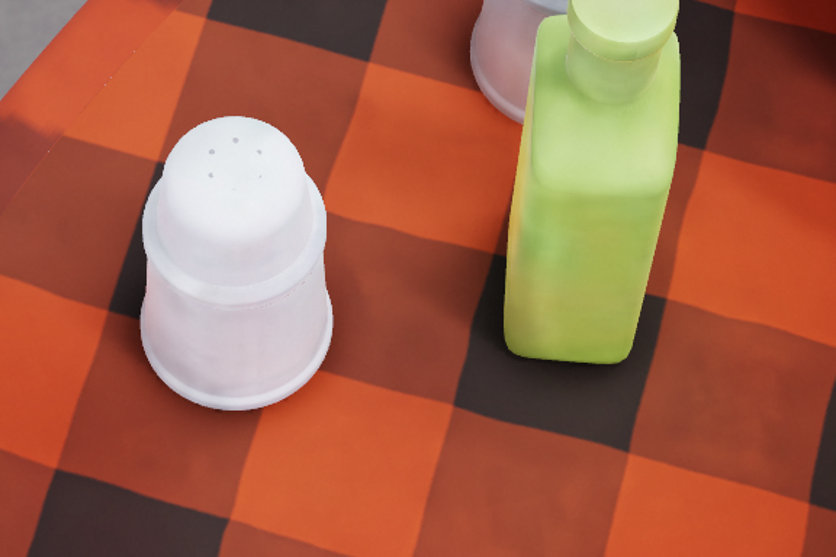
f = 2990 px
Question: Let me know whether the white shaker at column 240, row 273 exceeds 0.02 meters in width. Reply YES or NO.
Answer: YES

